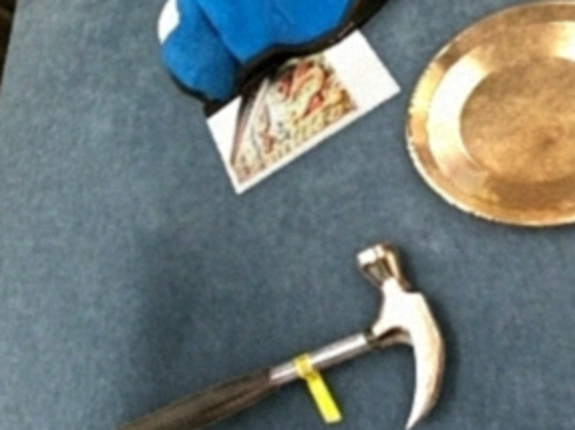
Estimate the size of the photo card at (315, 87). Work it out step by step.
Real span: about 14.3 cm
Endpoints: (219, 149), (373, 50)
Span in pixels = sqrt((373 - 219)^2 + (149 - 50)^2) = 183 px
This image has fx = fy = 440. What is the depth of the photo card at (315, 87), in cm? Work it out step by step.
Distance from the camera = focal length * real span / span in pixels = 440 * 14.3 / 183 = 34.4 cm
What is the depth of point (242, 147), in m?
0.36
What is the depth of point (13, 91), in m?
0.57
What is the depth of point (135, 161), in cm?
42.3
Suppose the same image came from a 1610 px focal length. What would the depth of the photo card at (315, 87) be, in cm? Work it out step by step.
Distance from the camera = focal length * real span / span in pixels = 1610 * 14.3 / 183 = 125.8 cm
